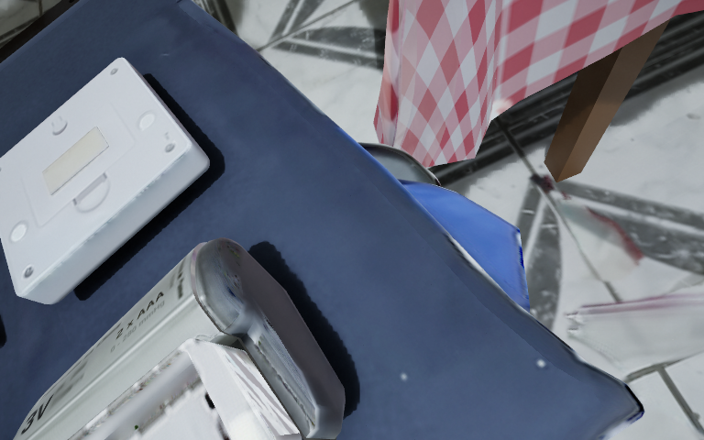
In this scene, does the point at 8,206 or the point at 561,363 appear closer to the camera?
the point at 561,363

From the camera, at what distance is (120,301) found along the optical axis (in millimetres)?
177

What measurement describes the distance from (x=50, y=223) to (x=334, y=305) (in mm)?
117

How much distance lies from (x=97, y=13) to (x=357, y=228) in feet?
0.746

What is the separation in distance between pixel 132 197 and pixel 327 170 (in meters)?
0.073

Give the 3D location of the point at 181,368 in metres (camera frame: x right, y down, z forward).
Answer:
(-0.039, 0.034, 0.099)

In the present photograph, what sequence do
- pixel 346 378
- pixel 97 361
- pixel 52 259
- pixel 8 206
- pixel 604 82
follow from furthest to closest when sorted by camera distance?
1. pixel 604 82
2. pixel 8 206
3. pixel 52 259
4. pixel 346 378
5. pixel 97 361

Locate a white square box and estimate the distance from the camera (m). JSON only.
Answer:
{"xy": [129, 162], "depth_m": 0.170}

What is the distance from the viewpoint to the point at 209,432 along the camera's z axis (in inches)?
3.63

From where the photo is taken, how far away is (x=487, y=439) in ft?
0.397

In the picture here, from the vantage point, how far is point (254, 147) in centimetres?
18.6

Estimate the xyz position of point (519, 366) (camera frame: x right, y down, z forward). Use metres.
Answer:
(0.048, 0.042, 0.125)

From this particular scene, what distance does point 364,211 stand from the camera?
0.159 meters

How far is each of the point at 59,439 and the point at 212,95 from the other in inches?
5.99

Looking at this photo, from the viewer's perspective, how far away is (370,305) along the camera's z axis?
0.145 meters

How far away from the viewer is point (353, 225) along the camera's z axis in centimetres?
15.8

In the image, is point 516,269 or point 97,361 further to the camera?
point 516,269

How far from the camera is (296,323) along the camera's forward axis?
133mm
